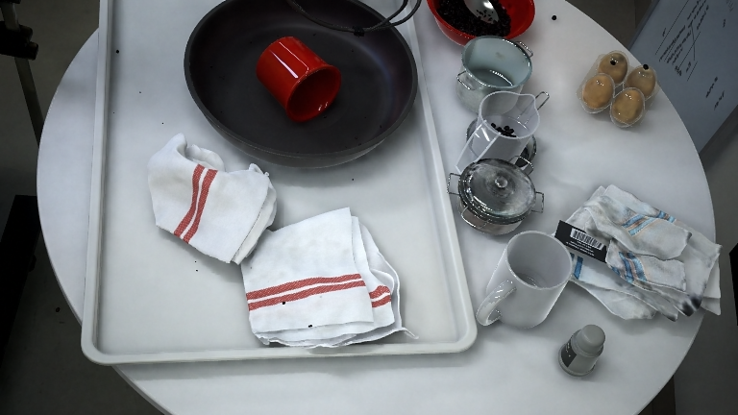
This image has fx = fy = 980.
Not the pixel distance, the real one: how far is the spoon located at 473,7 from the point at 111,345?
0.74 m

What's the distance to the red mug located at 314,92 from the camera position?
1.34 m

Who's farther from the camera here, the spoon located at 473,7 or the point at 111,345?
the spoon located at 473,7

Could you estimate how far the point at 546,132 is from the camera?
1.39 m

